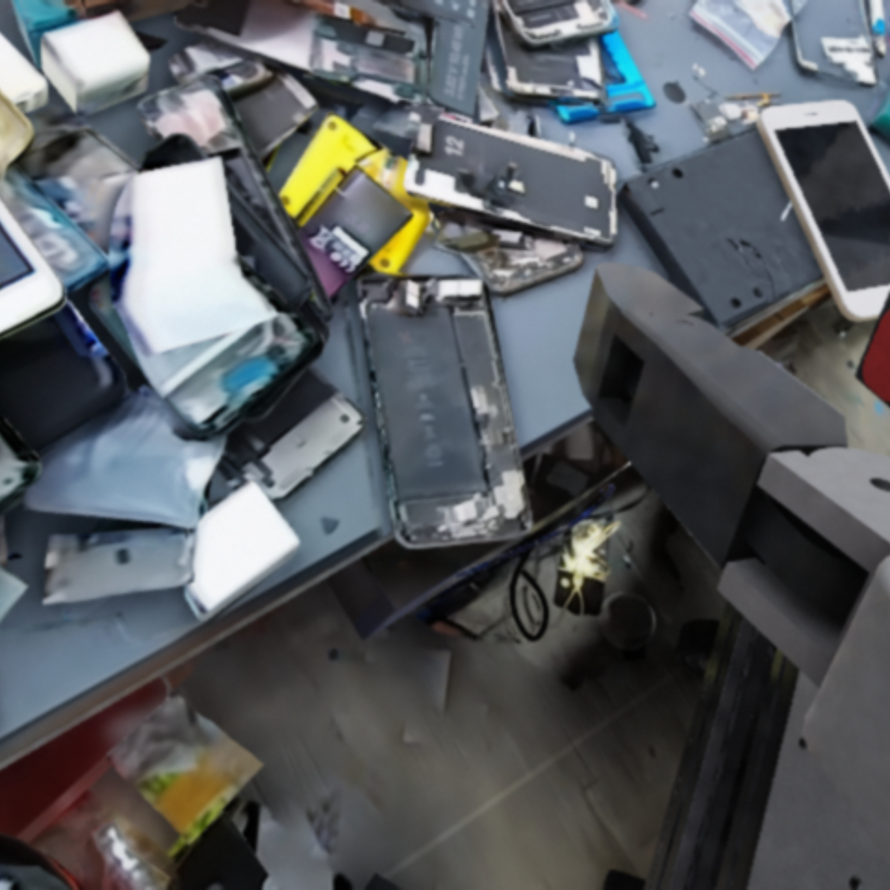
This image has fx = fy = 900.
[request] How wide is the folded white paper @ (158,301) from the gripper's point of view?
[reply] 6.2cm
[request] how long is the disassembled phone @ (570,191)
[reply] 13.3cm
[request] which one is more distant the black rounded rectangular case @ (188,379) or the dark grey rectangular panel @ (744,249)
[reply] the dark grey rectangular panel
